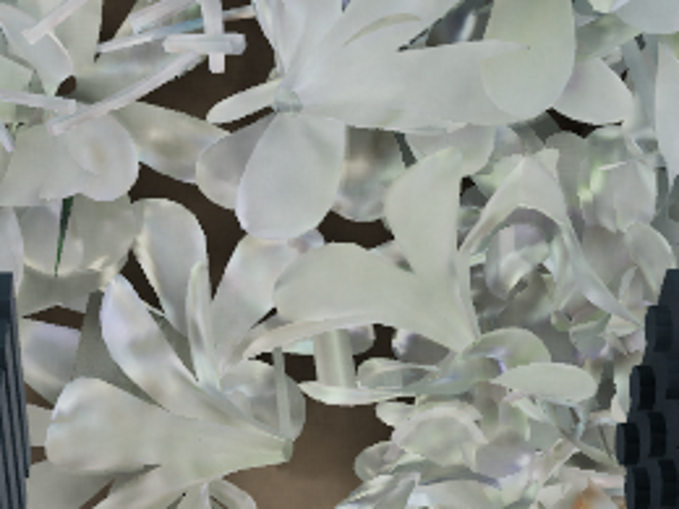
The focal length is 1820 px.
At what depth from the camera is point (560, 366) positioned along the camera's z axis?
0.571 ft

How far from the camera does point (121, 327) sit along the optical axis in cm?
17.2

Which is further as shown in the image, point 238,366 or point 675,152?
point 238,366

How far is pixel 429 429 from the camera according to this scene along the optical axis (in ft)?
0.62

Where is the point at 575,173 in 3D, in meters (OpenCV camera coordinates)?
(0.023, -0.008, 0.184)

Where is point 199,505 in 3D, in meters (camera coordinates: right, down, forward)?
(-0.014, 0.025, 0.182)

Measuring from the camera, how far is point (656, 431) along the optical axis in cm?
12.1

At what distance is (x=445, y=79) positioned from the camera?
15.6cm

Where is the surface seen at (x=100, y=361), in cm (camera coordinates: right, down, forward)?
(-2.4, 1.1, 18.1)

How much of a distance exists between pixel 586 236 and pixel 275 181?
0.04 metres

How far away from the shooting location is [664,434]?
121mm

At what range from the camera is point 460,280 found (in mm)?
173

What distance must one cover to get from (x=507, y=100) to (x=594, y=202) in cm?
3.4

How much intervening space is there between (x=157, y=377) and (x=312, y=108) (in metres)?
0.04

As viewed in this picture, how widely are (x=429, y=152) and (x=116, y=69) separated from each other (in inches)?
1.27

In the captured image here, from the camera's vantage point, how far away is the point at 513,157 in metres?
0.17

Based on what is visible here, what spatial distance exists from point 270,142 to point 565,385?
0.123 ft

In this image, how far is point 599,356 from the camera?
7.47 inches

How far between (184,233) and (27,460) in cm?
6.0

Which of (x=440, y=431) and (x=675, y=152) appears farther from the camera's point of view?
(x=440, y=431)
